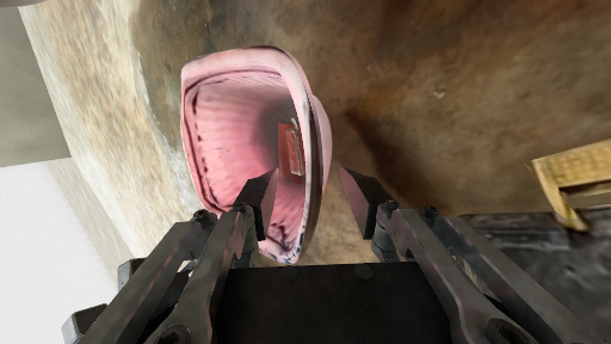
How far must you still advance to be level with the spot at (119, 277)? Answer in cm. Roughly is fine. Just the number. 6
How far must you still advance to be level with the spot at (75, 329)? Answer in cm. Roughly is fine. Just the number. 2
How far must you still advance to be level with the spot at (254, 67)? Answer in cm. Roughly is fine. Just the number. 6
The spot at (75, 329) left of the gripper? yes
